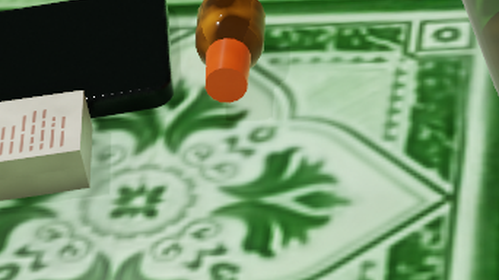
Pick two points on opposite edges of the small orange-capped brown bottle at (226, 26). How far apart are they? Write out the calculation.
Real size ≈ 3.5 cm
Opposite edges: (197, 25), (263, 29)
Apparent size = √((263 - 197)² + (29 - 25)²) = 66 px
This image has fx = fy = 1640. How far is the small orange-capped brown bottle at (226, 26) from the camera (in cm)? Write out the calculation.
Depth = focal length · real size / apparent size = 1640 · 3.5 / 66 = 87.0 cm
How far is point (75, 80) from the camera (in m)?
0.871
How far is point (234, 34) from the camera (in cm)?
85.8
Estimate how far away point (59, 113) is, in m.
0.829
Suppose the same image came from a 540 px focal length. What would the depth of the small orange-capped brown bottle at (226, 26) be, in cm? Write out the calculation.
Depth = focal length · real size / apparent size = 540 · 3.5 / 66 = 28.6 cm
